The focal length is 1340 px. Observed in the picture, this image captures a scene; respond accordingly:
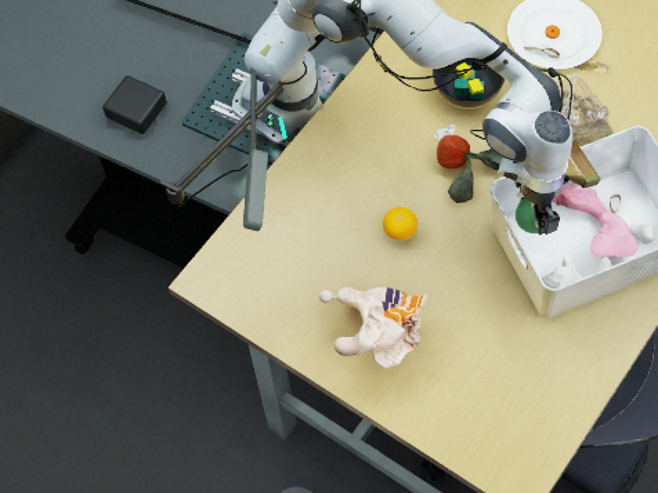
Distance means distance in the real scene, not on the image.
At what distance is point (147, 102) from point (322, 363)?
840 mm

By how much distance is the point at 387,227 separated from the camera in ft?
9.670

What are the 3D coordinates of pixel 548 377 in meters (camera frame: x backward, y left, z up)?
(-2.815, -0.460, -0.276)

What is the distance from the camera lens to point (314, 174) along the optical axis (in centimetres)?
307.7

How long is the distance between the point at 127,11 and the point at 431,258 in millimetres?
1094

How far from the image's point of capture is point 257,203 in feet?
8.675

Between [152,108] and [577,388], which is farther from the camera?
[152,108]

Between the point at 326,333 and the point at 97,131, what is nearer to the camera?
the point at 326,333

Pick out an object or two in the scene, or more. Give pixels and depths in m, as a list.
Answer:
- white plate (534, 13): 3.258 m
- pale pink crumpled cloth (382, 312): 2.805 m
- toy orange (405, 228): 2.938 m

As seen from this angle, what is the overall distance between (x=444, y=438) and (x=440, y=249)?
442 mm

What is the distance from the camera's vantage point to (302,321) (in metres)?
2.904

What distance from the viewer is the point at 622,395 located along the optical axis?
10.144 feet

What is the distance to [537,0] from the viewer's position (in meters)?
3.263

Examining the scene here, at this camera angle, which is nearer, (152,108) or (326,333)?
(326,333)

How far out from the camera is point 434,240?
2981mm

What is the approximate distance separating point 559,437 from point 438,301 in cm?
39.2

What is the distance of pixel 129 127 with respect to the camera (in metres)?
3.278

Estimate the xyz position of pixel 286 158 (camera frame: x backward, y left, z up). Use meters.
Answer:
(-3.102, 0.097, 0.204)
